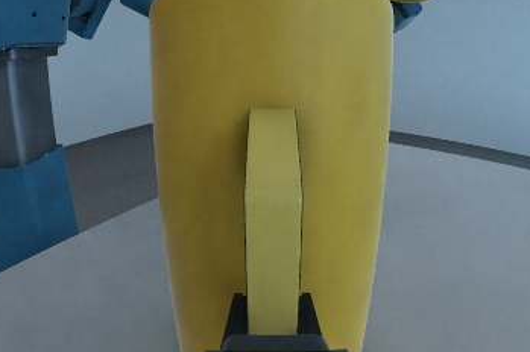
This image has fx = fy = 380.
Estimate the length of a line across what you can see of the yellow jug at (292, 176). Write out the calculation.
Actual size: about 12.3 cm
Edges: (156, 176), (385, 176)
Apparent size = 385 - 156 = 229 px
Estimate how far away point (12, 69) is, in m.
0.434
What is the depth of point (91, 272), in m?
0.399
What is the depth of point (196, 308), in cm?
21.2
